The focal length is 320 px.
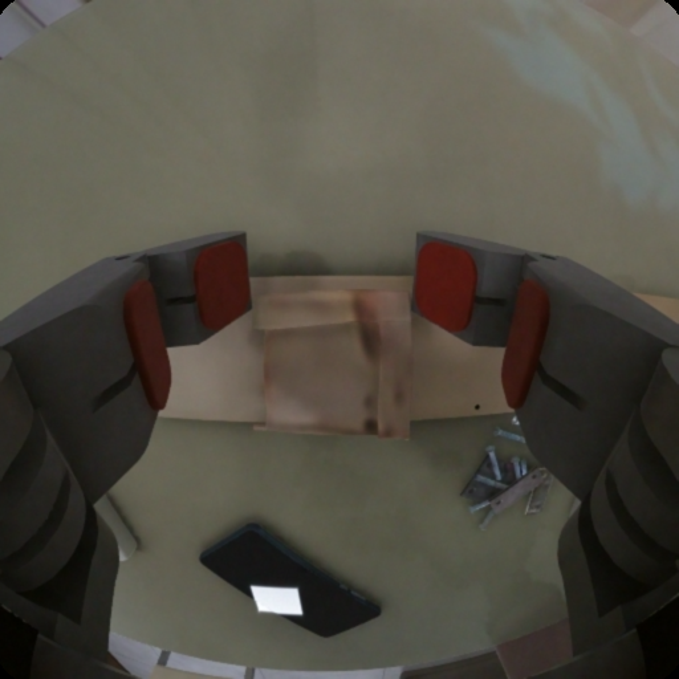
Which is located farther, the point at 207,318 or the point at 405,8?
the point at 405,8

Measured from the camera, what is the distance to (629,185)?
7.03 inches

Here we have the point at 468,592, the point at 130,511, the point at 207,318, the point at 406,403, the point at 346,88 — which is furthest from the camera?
the point at 468,592

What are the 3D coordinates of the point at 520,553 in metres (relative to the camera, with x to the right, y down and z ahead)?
(0.171, 0.203, 0.226)

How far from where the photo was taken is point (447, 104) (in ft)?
0.558

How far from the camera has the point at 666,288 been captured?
19.3cm

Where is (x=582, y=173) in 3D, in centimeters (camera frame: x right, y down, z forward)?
(18.9, -12.9, 17.8)

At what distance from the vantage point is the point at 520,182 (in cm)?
17.9

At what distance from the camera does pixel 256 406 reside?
0.179 meters

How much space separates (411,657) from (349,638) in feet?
0.345

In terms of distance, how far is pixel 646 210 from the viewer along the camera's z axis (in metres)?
0.182

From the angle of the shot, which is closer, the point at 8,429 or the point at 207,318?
the point at 8,429

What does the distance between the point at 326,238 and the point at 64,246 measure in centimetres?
20.1

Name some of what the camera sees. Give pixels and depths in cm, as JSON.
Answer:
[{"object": "black phone", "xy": [234, 560], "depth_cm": 20.5}, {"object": "silver metal hinge", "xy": [504, 501], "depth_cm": 20.2}]

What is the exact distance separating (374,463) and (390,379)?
0.091m

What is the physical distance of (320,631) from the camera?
0.223 metres

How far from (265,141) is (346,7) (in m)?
0.142

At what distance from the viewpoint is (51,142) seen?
0.160m
